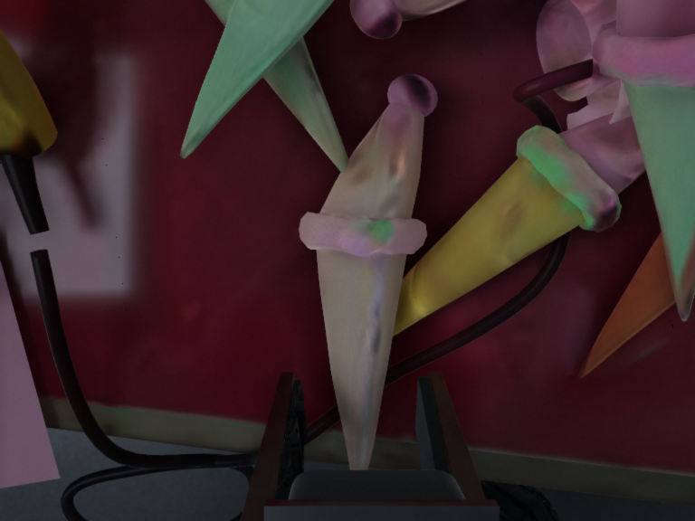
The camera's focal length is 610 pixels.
Estimate the distance between the camera and the long cream cone at (361,286).
=> 16.6 centimetres
Estimate the distance between the camera and the green cone at (261,22).
=> 13.4 centimetres
Estimate the distance between the camera and the yellow cone at (588,178).
=> 15.6 centimetres
